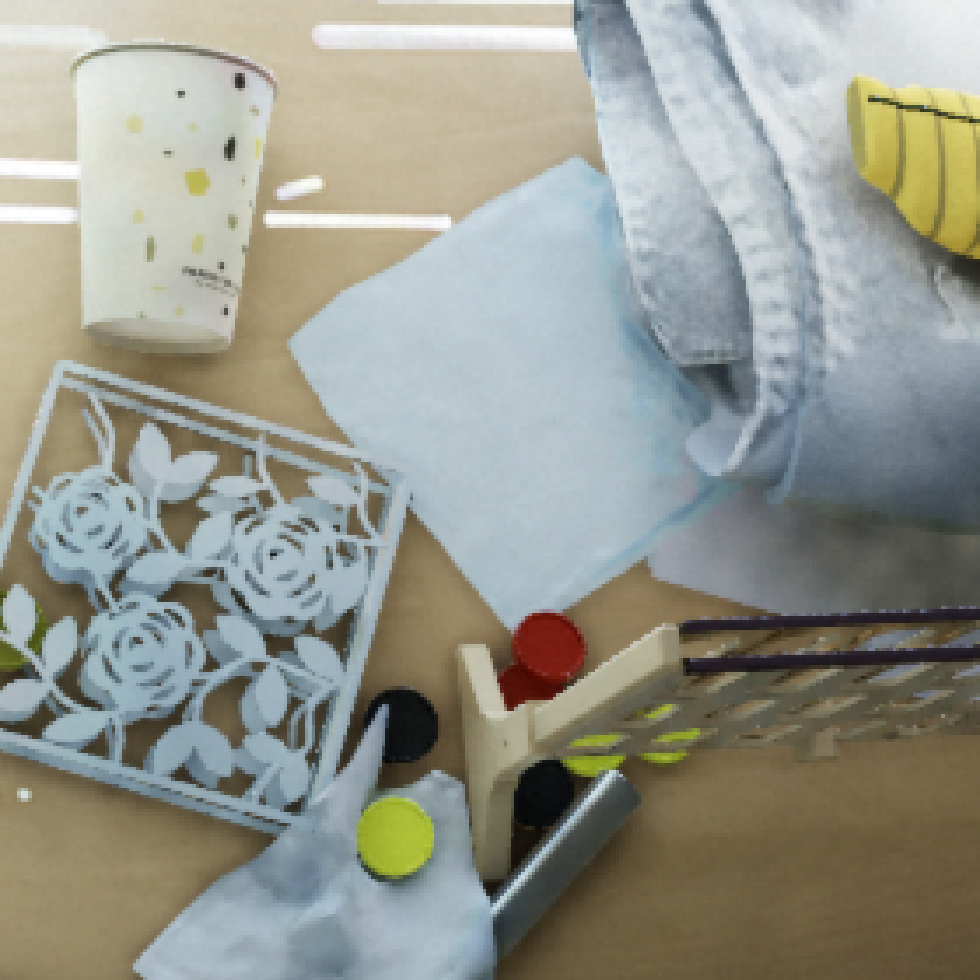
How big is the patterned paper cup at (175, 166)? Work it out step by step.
Physical span ≈ 13.1 cm
Edge pixels: (175, 42), (175, 353)
Span in pixels = 353 - 42 = 311 px
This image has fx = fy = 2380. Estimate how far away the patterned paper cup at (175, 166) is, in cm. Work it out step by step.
Depth = focal length * physical span / span in pixels = 2380 * 13.1 / 311 = 100.3 cm
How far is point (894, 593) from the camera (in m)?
1.047
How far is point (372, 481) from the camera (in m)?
1.009
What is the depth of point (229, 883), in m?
0.956
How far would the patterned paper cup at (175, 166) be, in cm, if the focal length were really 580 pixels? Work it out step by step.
Depth = focal length * physical span / span in pixels = 580 * 13.1 / 311 = 24.4 cm
